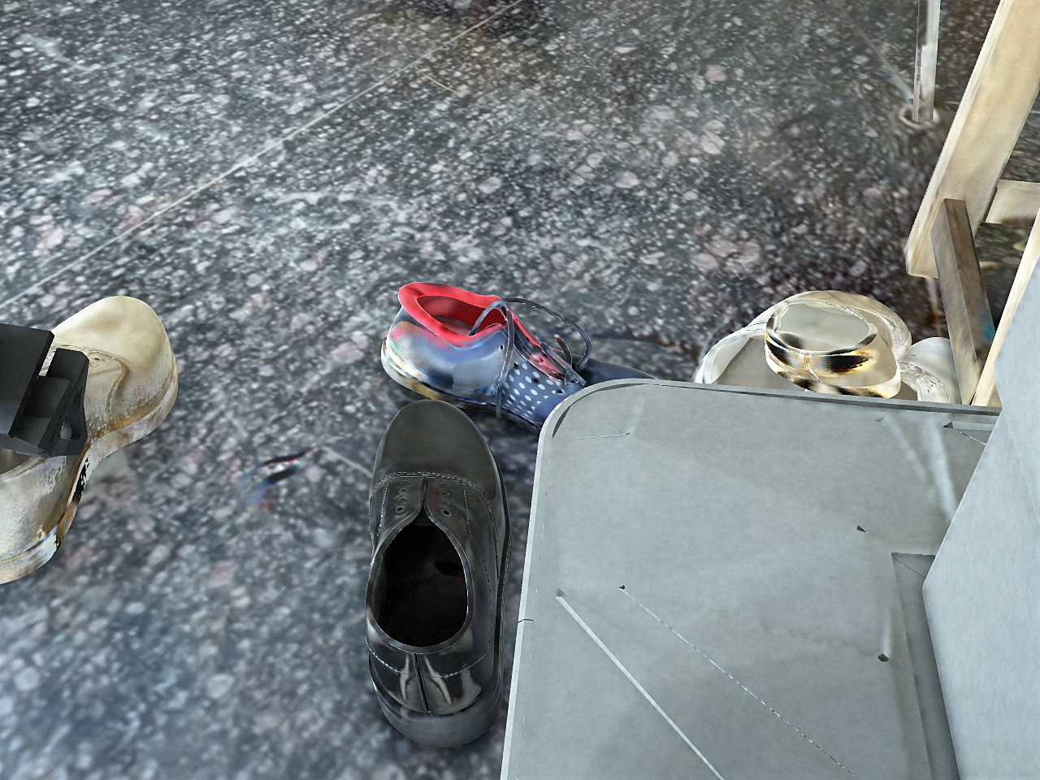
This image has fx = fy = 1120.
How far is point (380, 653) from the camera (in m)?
0.642
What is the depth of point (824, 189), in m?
1.121
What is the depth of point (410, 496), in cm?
71.9
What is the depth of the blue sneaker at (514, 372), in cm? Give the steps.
Physical size ≈ 9.3 cm
Edges: (499, 417), (539, 303)
Size in the image = sqrt((539 - 499)^2 + (417 - 303)^2) = 121 px
Depth = focal length * physical size / size in the image = 1120 * 9.3 / 121 = 86.1 cm
